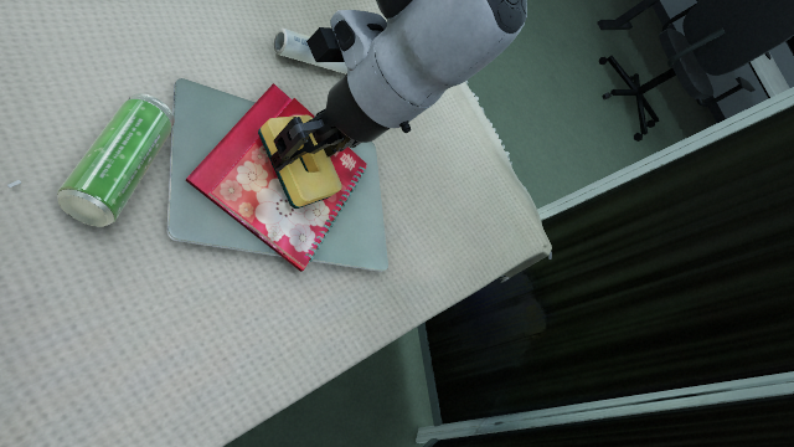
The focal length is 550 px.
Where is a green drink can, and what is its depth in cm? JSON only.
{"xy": [111, 169], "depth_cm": 52.9}
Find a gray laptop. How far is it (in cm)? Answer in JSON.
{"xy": [201, 111], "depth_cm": 67.2}
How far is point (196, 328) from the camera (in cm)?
58.4
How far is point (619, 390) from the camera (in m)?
1.187
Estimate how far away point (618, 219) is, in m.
1.239
